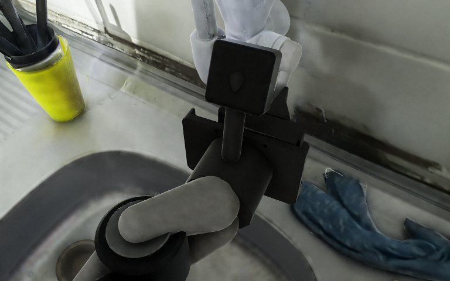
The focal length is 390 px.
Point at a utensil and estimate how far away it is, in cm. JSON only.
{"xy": [41, 6], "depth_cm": 50.1}
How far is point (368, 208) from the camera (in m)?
0.461
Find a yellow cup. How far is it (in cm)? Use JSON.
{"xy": [37, 60], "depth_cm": 48.2}
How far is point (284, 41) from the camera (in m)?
0.358
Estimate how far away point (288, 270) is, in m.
0.491
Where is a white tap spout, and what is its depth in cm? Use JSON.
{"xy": [208, 31], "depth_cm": 31.4}
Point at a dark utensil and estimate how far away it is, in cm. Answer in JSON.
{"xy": [7, 4], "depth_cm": 48.9}
